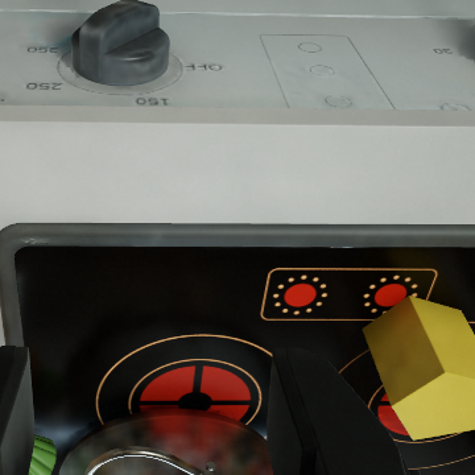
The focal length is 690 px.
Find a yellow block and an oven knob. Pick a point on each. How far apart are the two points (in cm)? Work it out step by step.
Yellow block: at (441, 397), depth: about 25.8 cm
Oven knob: at (136, 52), depth: about 27.0 cm
Difference in the image plane: about 17.4 cm
Depth difference = 27.0 - 25.8 = 1.2 cm
Straight-line distance = sqrt(difference in the image plane^2 + depth difference^2) = sqrt(17.4^2 + 1.2^2) = 17.4 cm
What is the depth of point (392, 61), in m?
0.302
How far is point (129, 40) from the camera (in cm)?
27.9
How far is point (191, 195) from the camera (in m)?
0.252
